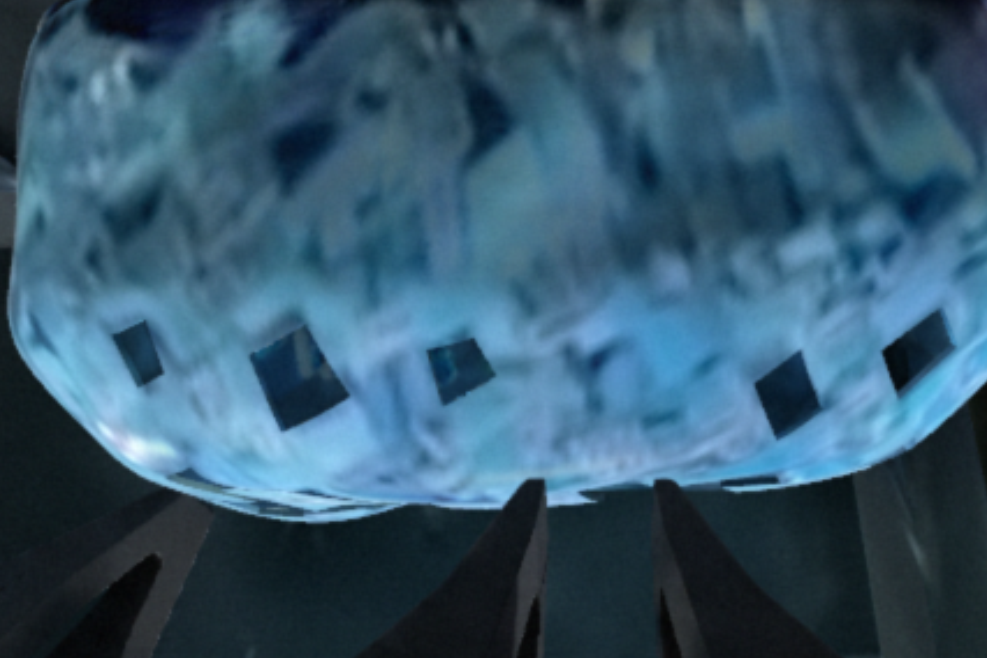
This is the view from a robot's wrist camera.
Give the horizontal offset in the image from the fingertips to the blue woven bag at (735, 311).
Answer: right by 2.5 cm
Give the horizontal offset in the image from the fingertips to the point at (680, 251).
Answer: right by 1.5 cm
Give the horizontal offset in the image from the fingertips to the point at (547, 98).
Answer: left by 1.1 cm
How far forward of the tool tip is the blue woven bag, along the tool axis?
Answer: 3.4 cm
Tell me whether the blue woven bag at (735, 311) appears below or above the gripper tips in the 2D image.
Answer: above
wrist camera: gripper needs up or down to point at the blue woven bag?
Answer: up
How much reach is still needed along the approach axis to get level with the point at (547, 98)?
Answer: 6.6 cm
